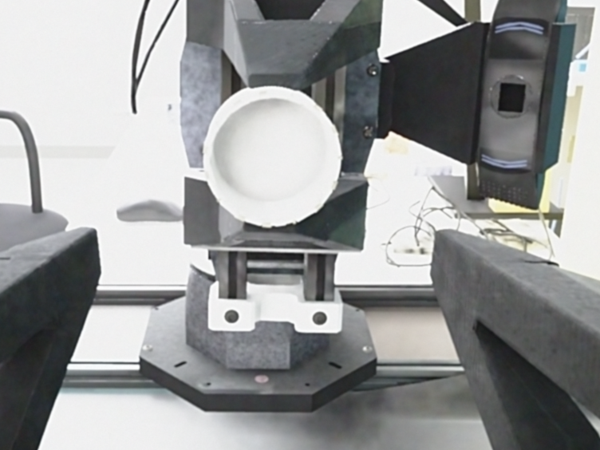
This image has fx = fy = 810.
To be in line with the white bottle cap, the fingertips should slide 0.004 m left.
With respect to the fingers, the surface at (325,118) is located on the right.
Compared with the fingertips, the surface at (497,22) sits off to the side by 0.091 m right.
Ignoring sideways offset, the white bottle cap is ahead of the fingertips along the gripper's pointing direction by 0.033 m.
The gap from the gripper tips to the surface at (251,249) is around 0.106 m.
